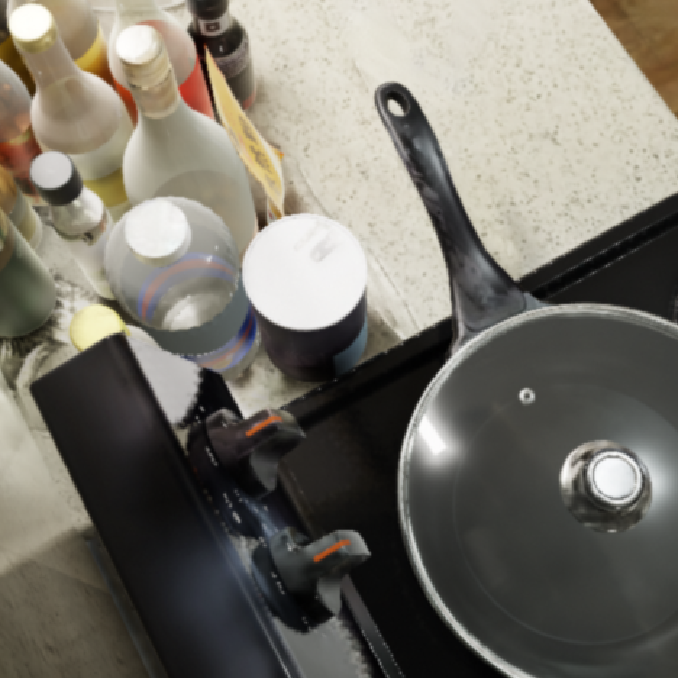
How far off is the dark frying pan at x=500, y=293 from the small bottle at x=64, y=184?
Answer:
around 305 millimeters
Estimate depth: the dark container at x=322, y=315.
Answer:
around 760 millimeters
Camera-to-spot at x=86, y=570 range?
Answer:
around 809 millimeters
Tell me the distance from the viewpoint to the small bottle at x=64, y=184.
Answer:
around 726 millimeters
What's the depth of the spot at x=309, y=252 in this frame?
Answer:
around 773 millimeters
The dark frying pan at x=500, y=293 vs the spot at x=22, y=562, which is nearer the lens?
Answer:
the spot at x=22, y=562
I want to know how far the spot at x=635, y=3 is from the camera.
Answer:
around 1999 millimeters
